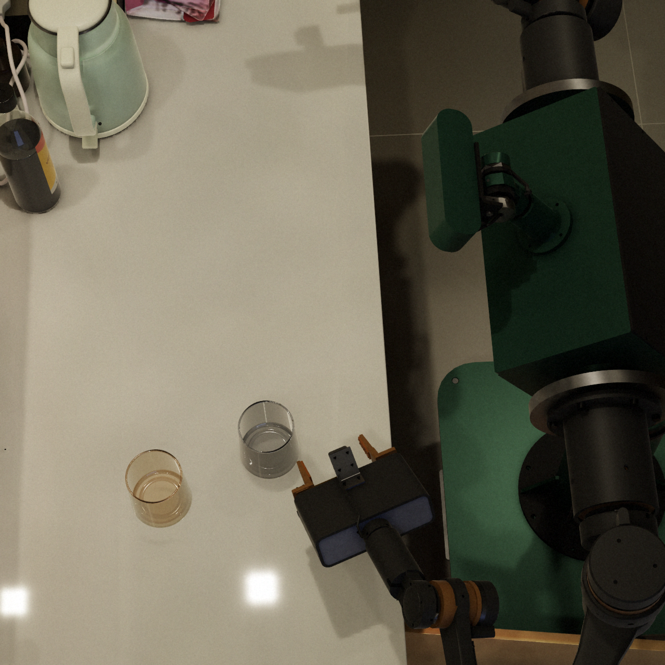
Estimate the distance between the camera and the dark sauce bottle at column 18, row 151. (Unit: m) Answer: 1.96 m
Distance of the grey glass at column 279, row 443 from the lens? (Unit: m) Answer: 1.94 m
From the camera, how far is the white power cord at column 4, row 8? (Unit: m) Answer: 2.14 m
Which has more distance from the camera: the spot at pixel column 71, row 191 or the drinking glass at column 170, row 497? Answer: The spot at pixel column 71, row 191
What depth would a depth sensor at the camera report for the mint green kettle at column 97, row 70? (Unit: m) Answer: 2.03 m
